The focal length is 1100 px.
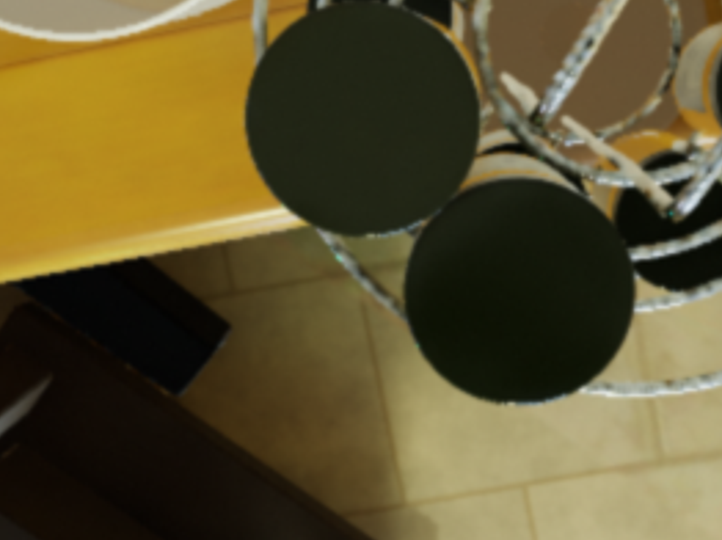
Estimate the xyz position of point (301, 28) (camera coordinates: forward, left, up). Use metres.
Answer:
(0.201, 0.011, 0.044)

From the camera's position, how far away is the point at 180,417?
4.226ft

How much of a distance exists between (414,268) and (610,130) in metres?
0.198

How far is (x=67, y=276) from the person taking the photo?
126.2cm

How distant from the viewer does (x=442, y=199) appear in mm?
205

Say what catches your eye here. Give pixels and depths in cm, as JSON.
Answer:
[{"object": "wire spice rack", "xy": [596, 56], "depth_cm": 41.6}]

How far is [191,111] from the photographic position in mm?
445

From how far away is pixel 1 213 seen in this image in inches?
18.12

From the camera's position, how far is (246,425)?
1393 millimetres

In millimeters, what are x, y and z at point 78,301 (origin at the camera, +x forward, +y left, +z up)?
(1266, 316, -35)

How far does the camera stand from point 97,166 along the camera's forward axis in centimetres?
45.3

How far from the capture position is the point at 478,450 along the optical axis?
1371 mm
